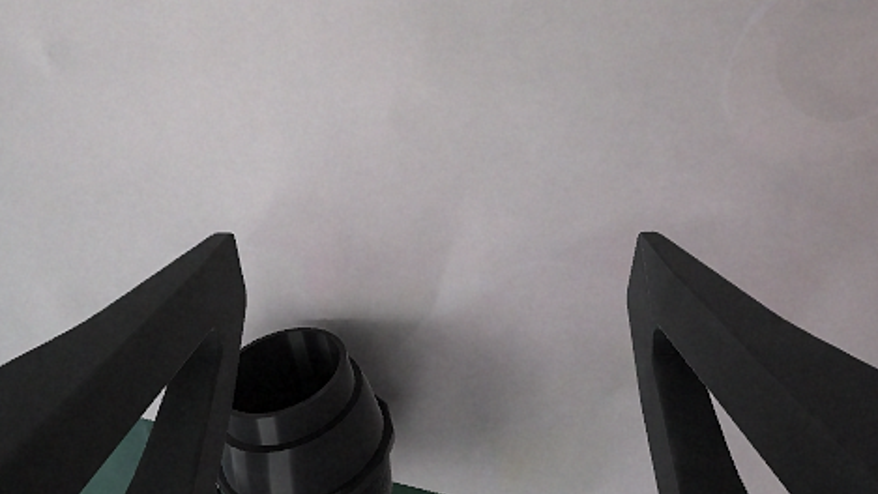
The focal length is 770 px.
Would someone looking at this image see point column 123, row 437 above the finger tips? No.
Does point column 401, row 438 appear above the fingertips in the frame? No.
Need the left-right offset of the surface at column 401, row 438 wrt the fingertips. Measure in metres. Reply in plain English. Just about 0.012 meters to the left.
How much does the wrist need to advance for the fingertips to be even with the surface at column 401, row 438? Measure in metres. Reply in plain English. 0.068 meters ahead.
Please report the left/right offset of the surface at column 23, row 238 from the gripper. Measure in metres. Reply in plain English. For the surface at column 23, row 238: 0.120 meters to the left.
